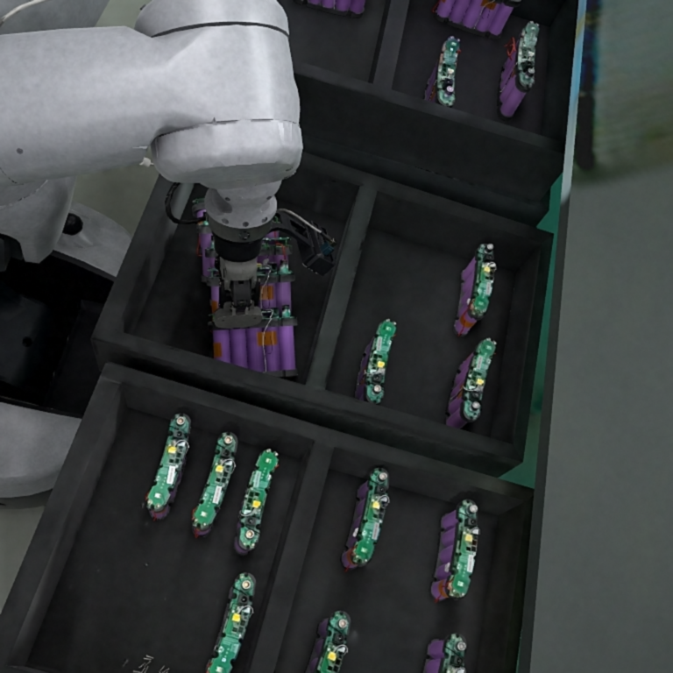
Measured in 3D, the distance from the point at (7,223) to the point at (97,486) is 13.2 in.
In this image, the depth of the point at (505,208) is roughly 46.1 in.
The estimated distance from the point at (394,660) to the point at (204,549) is 10.6 in.
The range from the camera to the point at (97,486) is 37.9 in.
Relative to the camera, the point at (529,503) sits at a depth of 37.9 in.
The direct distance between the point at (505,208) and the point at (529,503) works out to 17.8 in.
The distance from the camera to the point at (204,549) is 37.7 in.
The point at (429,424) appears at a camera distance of 38.5 in.
